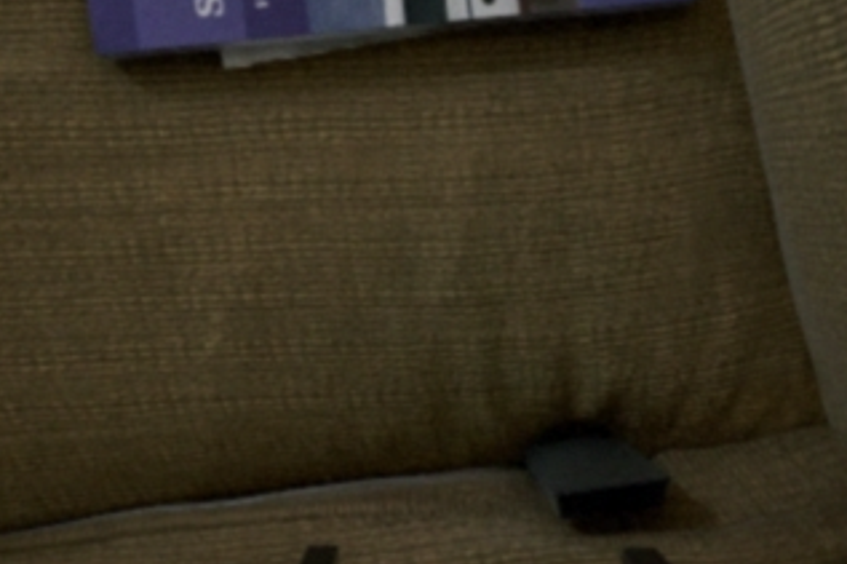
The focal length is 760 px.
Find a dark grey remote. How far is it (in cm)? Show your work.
Pixel: (581, 487)
Opposite edges: (537, 483), (659, 467)
Size in pixels = sqrt((659 - 537)^2 + (483 - 467)^2) = 123 px
True size: about 5.1 cm
Distance = focal length * true size / size in pixels = 760 * 5.1 / 123 = 31.5 cm
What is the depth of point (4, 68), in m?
0.296
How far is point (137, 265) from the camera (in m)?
0.314
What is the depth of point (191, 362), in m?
0.327
